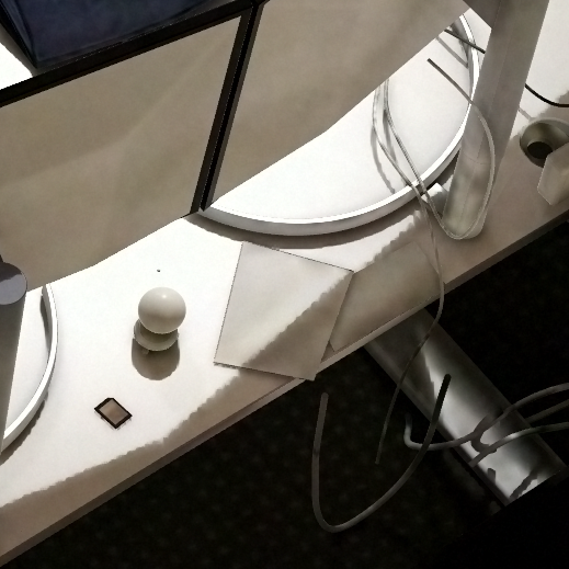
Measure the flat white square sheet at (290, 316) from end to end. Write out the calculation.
Real size ~ 11.2 cm
Endpoints: (228, 301), (333, 327)
Apparent size = sqrt((333 - 228)**2 + (327 - 301)**2) = 108 px
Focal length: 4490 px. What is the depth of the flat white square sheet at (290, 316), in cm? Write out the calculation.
Distance from the camera = focal length * real size / apparent size = 4490 * 11.2 / 108 = 465.6 cm
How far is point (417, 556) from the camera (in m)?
5.41
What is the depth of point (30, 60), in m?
4.78
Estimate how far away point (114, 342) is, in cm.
459.8
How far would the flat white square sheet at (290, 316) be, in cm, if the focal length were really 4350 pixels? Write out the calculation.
Distance from the camera = focal length * real size / apparent size = 4350 * 11.2 / 108 = 451.1 cm
